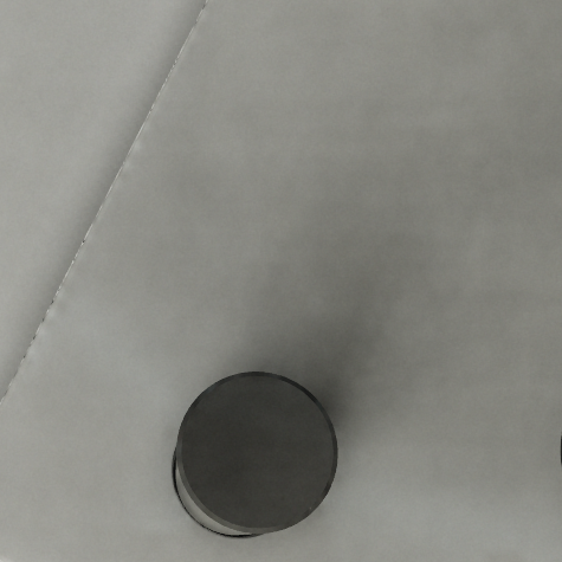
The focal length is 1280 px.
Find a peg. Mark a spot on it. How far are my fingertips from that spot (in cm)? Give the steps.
Where the fingertips would meet: at (270, 414), depth: about 11.0 cm
Peg: at (227, 476), depth: about 12.7 cm
Forward = object depth - fingertip depth = 12.7 - 11.0 = 1.7 cm
Right of the fingertips: about -0.3 cm
Down from the fingertips: about 0.8 cm
Distance = sqrt(forward^2 + right^2 + down^2) = sqrt(1.7^2 + (-0.3)^2 + 0.8^2) = 1.9 cm
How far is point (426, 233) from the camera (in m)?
0.167
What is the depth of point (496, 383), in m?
0.163
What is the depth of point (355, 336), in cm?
16.5
